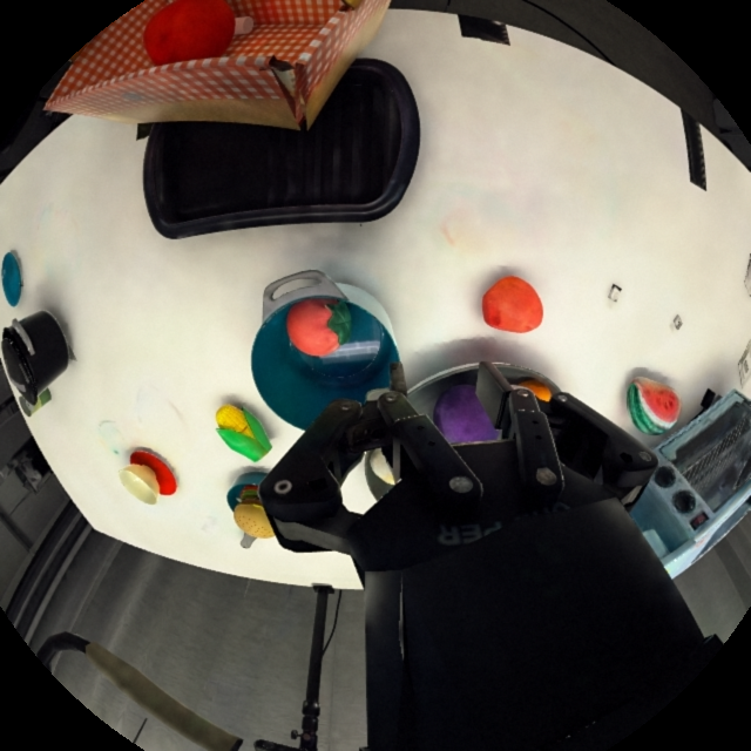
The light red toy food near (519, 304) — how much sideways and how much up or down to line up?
Right 0.080 metres, up 0.029 metres.
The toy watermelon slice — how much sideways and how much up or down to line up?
Right 0.310 metres, down 0.080 metres.
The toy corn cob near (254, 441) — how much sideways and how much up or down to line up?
Left 0.172 metres, down 0.126 metres.
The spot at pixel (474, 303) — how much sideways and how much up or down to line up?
Right 0.057 metres, up 0.018 metres.
